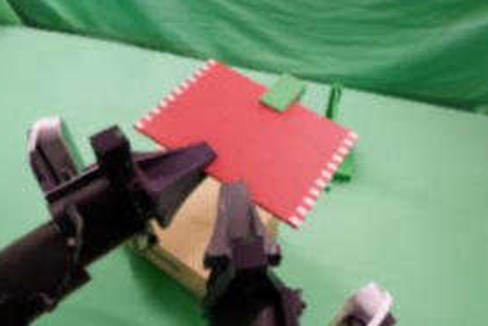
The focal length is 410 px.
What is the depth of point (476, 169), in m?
0.724
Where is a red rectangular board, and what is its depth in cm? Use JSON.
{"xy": [256, 144], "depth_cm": 38.2}
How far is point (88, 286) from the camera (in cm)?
58.1
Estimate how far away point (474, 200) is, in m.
0.686
